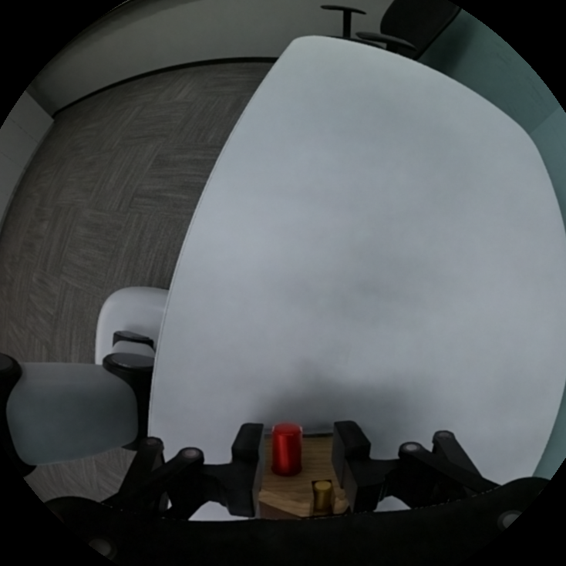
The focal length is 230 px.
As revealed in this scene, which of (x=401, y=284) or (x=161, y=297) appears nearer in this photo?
(x=401, y=284)

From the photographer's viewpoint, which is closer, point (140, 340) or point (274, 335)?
point (274, 335)

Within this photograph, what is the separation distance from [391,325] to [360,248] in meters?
0.065

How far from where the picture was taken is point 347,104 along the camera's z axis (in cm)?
20.1

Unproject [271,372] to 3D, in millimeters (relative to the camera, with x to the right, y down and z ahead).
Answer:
(-9, 65, 156)

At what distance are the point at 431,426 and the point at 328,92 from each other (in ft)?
1.247

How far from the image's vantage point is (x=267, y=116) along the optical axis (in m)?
0.198

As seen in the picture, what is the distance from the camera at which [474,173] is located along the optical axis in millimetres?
185

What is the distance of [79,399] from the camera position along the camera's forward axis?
0.651 ft

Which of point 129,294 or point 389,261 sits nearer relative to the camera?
point 389,261

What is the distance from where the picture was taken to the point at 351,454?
1.94 inches

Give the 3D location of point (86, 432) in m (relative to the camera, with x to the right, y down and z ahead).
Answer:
(-0.299, 0.224, 0.192)

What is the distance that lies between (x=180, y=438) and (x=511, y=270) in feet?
1.252

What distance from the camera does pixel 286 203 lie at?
17.8 cm

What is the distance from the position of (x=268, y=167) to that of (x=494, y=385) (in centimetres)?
31.9

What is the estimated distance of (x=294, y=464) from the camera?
0.094m

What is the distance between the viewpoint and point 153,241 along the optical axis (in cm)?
97.8
